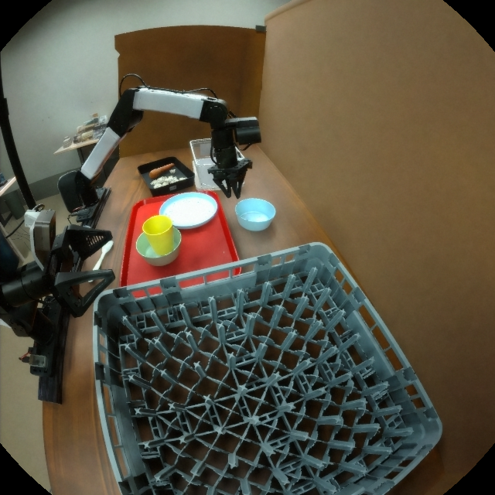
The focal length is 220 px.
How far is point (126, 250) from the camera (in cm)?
52.7
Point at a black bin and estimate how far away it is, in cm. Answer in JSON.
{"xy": [175, 187], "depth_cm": 75.4}
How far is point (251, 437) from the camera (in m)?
0.270
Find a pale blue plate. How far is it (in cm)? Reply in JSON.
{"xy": [194, 209], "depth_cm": 68.5}
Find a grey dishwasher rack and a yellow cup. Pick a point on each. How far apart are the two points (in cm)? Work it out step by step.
Grey dishwasher rack: pixel (325, 263), depth ≈ 46.8 cm
Yellow cup: pixel (160, 230), depth ≈ 54.7 cm
Difference across the image ≈ 41.5 cm
Depth difference = 54.7 − 46.8 = 7.9 cm
Straight-line distance = √(difference across the image² + depth difference²) = √(41.5² + 7.9²) = 42.2 cm
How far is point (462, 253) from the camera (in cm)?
23.5
